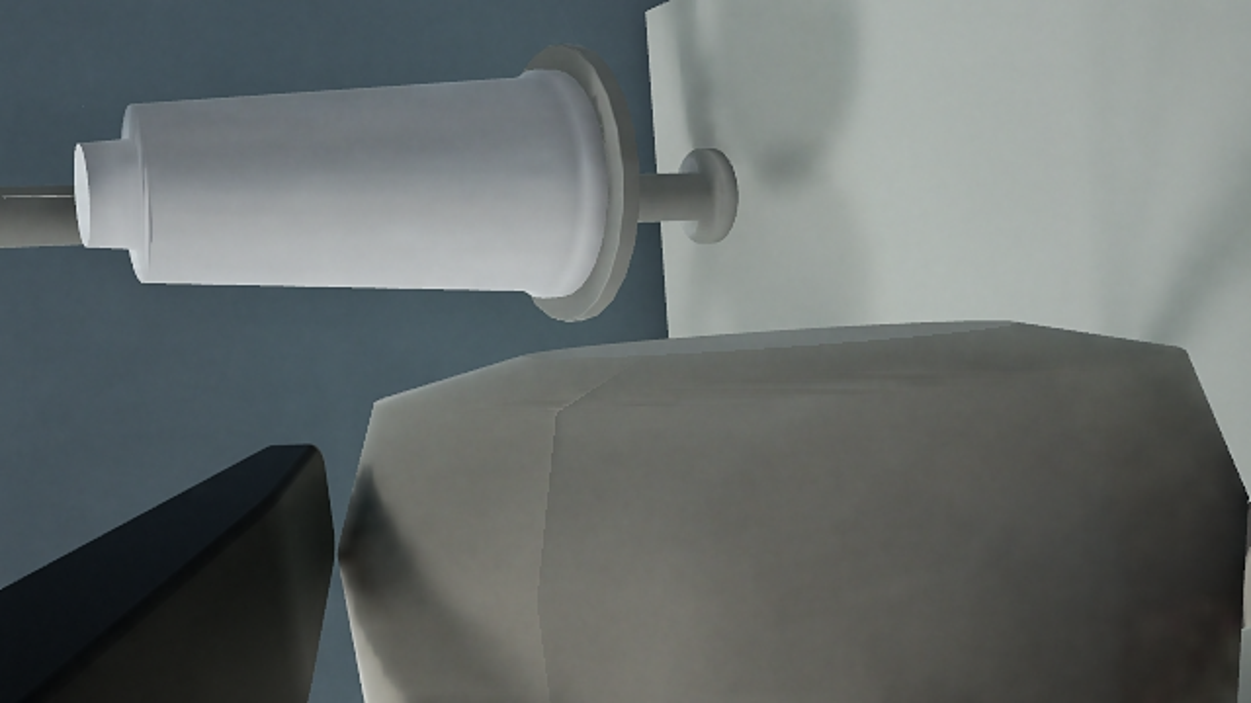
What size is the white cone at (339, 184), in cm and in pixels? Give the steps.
Physical span ~ 12.6 cm
Edge pixels: (74, 184), (607, 184)
Apparent span = 607 - 74 = 533 px
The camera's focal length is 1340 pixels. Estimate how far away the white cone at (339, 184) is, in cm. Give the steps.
Depth = focal length * physical span / apparent span = 1340 * 12.6 / 533 = 31.7 cm
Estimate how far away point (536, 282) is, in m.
0.36
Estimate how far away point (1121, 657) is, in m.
0.09
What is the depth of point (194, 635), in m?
0.08
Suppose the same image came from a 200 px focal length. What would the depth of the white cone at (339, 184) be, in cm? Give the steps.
Depth = focal length * physical span / apparent span = 200 * 12.6 / 533 = 4.7 cm
